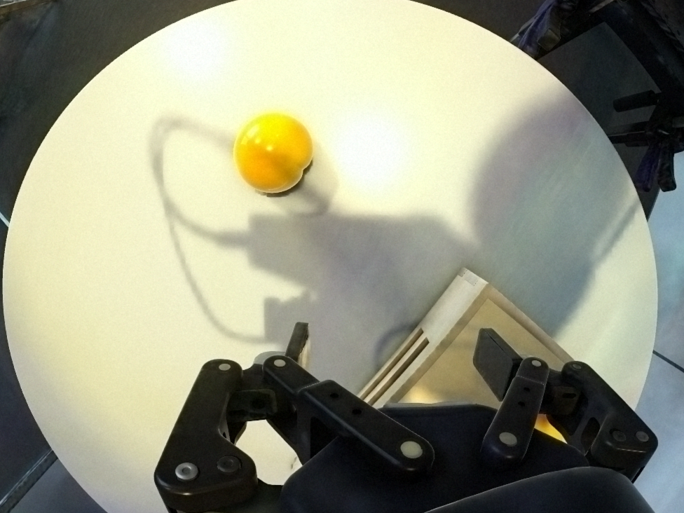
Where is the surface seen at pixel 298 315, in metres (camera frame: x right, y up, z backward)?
(-0.038, -0.053, -0.284)

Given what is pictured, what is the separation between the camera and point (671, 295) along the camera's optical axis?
2.430 feet

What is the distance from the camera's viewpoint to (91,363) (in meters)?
0.301

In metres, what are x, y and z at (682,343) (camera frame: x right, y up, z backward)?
(1.135, -0.281, -0.616)

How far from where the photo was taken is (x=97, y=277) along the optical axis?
0.279 metres

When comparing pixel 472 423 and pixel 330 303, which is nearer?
pixel 472 423

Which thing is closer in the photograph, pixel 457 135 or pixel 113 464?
pixel 457 135

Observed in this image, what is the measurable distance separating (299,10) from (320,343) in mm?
306

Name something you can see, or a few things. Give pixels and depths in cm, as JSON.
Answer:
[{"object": "round fruit", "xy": [270, 166], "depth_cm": 20.9}]

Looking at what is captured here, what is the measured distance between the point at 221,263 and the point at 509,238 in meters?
0.262

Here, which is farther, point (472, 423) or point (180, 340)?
point (180, 340)

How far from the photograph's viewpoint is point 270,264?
275 mm

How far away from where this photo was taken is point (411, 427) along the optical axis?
80 millimetres

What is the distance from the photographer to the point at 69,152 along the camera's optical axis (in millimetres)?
253

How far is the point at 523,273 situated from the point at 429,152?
5.73 inches

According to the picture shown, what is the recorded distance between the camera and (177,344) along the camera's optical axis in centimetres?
29.2

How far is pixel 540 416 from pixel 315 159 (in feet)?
0.979

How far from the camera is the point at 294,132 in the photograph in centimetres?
21.1
